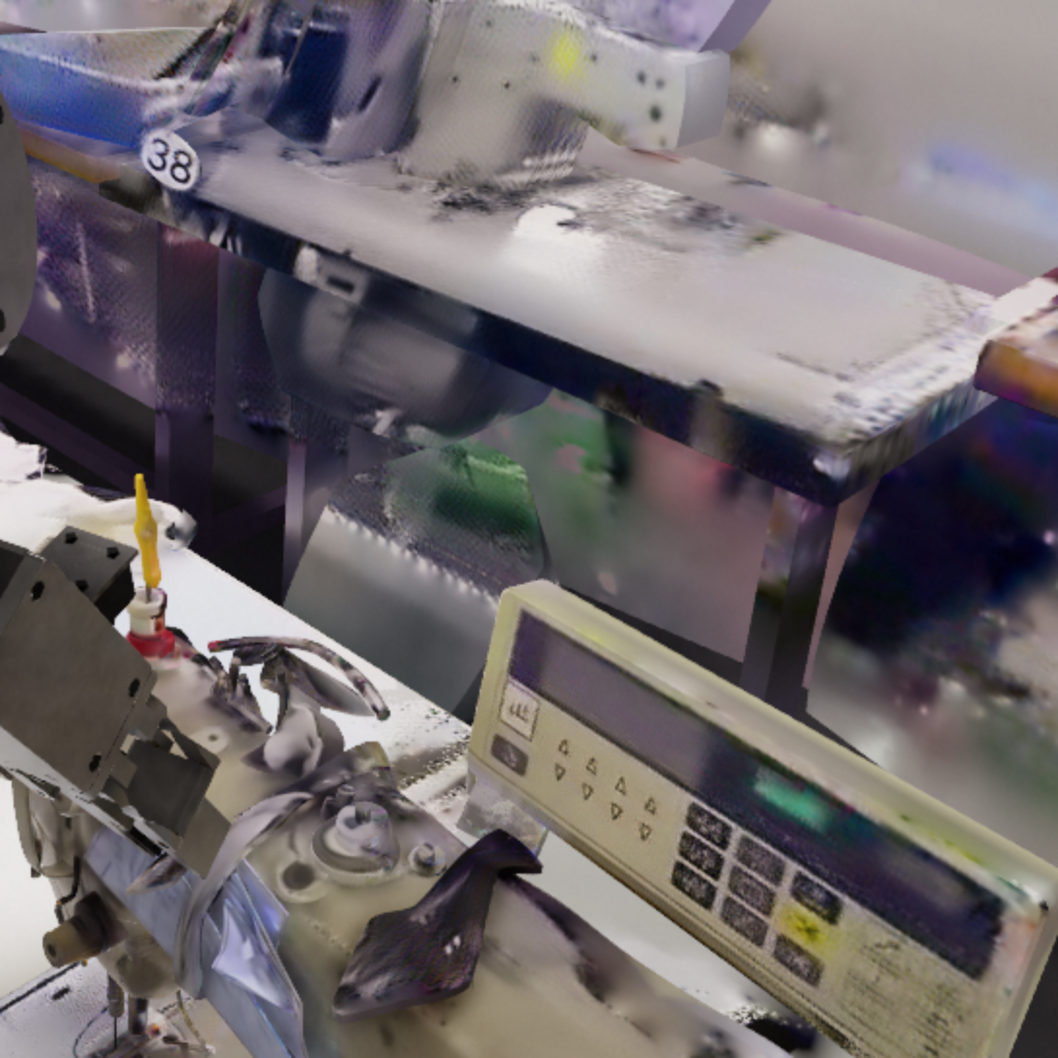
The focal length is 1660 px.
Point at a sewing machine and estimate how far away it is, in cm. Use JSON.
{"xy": [936, 989], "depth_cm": 54.8}
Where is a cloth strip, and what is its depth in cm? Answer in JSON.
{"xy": [191, 944], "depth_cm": 66.2}
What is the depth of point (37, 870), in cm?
74.1
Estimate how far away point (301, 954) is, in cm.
63.1
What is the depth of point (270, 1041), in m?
0.625
